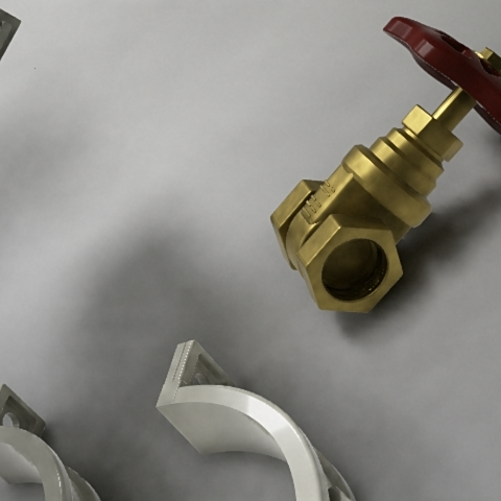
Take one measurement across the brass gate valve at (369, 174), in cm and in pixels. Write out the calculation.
True size ≈ 7.3 cm
Endpoints: (282, 253), (499, 57)
Size in the image = √((499 - 282)² + (253 - 57)²) = 292 px
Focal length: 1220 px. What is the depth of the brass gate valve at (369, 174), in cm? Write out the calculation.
Depth = focal length × true size / size in the image = 1220 × 7.3 / 292 = 30.5 cm
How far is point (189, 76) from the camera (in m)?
0.481
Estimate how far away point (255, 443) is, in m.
0.292
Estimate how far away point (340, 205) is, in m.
0.304
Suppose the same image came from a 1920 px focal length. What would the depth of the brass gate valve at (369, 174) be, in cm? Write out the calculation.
Depth = focal length × true size / size in the image = 1920 × 7.3 / 292 = 48.0 cm
